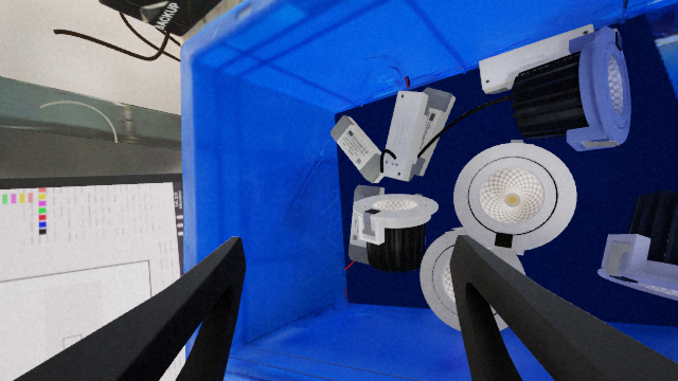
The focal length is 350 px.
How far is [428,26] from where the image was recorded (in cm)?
27.9

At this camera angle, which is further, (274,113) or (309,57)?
(274,113)

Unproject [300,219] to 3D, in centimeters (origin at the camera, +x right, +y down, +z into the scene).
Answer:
(-4.3, 3.3, 39.0)

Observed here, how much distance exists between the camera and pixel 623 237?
239mm

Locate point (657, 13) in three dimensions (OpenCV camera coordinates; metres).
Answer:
(0.259, -0.144, 0.282)

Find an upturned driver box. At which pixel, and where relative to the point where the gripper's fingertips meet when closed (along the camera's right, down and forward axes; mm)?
(410, 129), offset (71, -82, 244)

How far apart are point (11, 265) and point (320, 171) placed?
0.346 m

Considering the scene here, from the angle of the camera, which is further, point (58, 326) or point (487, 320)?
point (58, 326)

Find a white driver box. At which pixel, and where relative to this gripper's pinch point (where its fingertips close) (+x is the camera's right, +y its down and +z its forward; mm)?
(367,148), offset (30, -69, 299)

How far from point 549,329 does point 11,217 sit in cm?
50.3

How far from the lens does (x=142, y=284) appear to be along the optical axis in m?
0.422

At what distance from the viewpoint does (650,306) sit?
27.6 centimetres

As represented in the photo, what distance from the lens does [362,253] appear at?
410mm

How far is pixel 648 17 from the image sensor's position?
28.5 cm

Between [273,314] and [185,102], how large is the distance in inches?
8.48

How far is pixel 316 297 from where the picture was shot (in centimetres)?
39.6

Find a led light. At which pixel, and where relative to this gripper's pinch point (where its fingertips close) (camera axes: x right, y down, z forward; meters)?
(505, 205), offset (0.138, -0.006, 0.179)

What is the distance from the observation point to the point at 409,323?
334 mm

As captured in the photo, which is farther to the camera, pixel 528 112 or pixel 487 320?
pixel 528 112

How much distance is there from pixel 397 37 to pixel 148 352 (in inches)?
11.44
